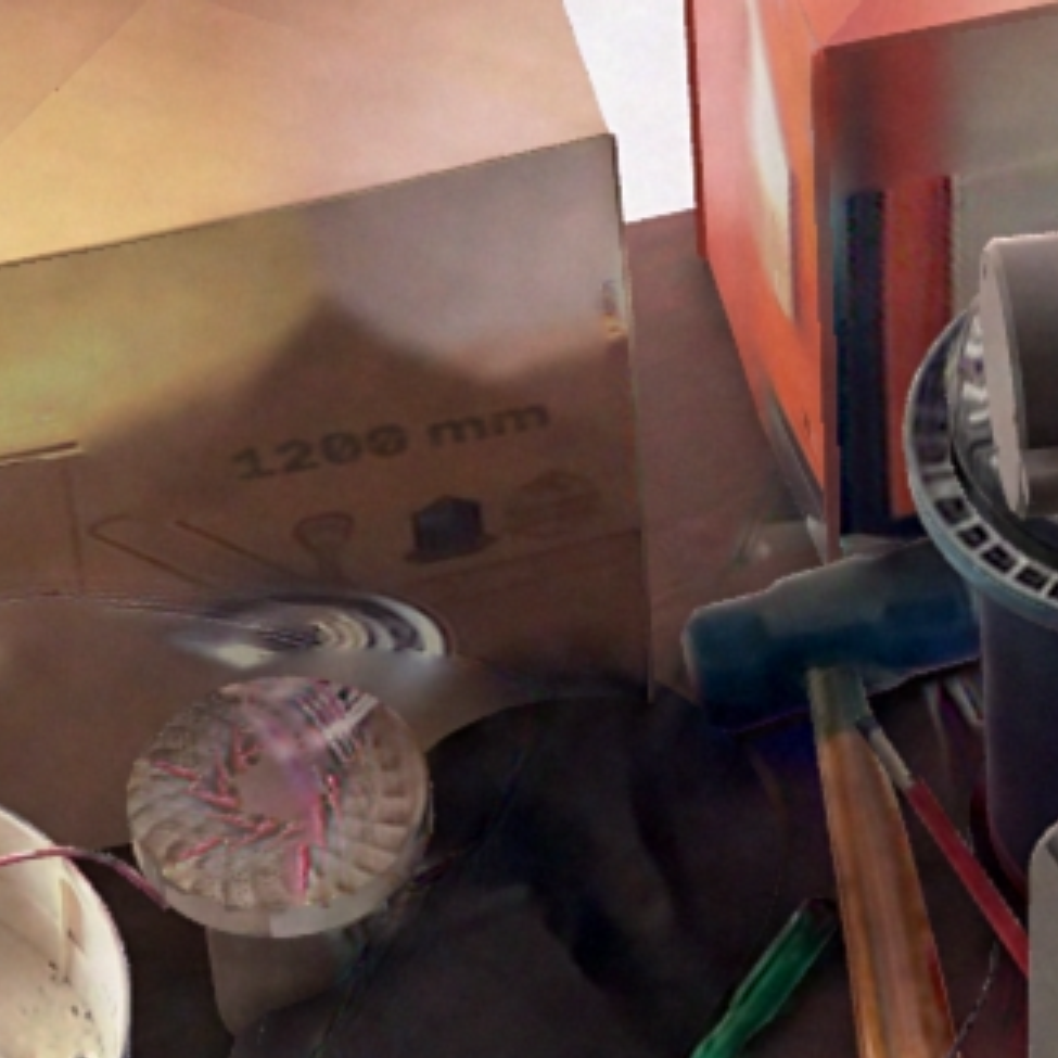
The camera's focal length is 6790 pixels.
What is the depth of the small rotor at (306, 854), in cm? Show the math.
Actual size ~ 9.2 cm
Edges: (217, 690), (364, 959)
Size in pixels = sqrt((364 - 217)**2 + (959 - 690)**2) = 307 px
Distance = focal length * actual size / size in pixels = 6790 * 9.2 / 307 = 203.5 cm
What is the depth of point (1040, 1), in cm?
200.2
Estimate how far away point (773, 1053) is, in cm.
207.2
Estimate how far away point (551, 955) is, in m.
2.042
